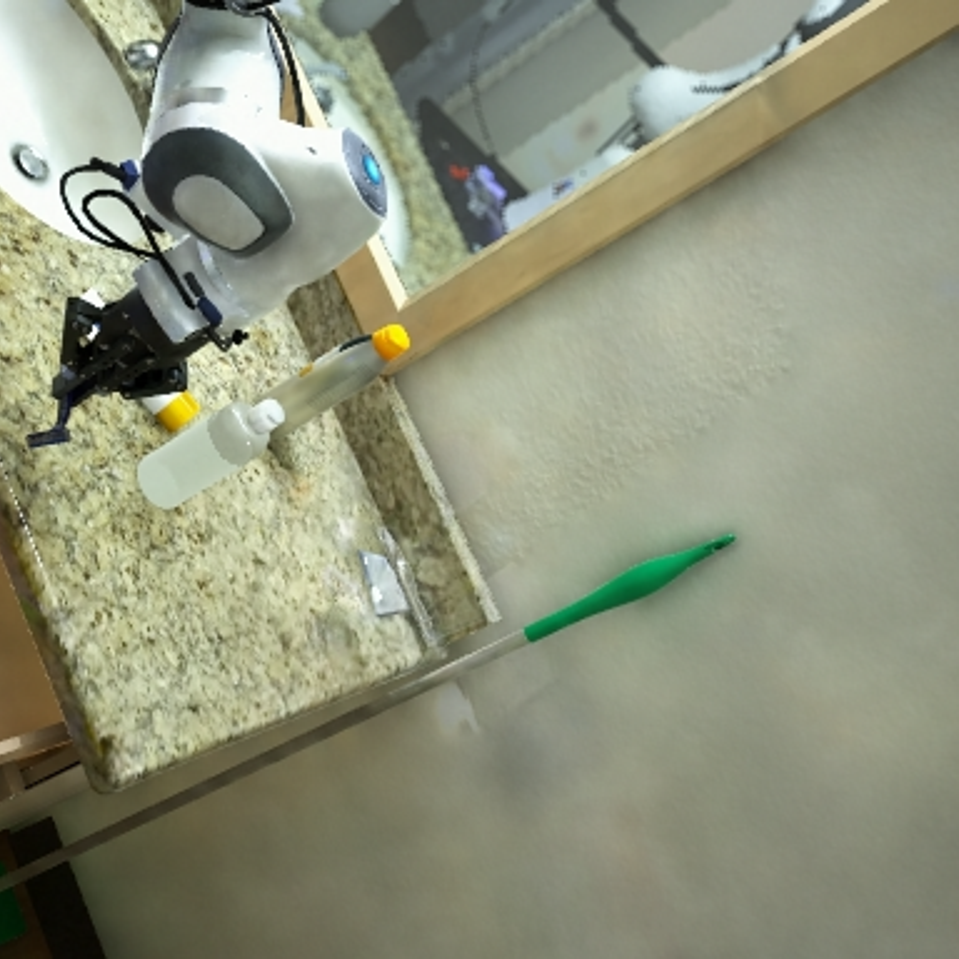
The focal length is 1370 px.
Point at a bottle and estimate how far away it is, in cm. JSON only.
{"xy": [308, 400], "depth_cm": 146.5}
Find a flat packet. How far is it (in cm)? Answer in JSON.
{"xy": [383, 585], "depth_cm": 154.5}
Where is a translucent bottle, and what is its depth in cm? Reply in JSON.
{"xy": [186, 465], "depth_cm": 127.5}
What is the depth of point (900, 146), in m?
1.283
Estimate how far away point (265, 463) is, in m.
1.486
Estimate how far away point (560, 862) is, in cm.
154.7
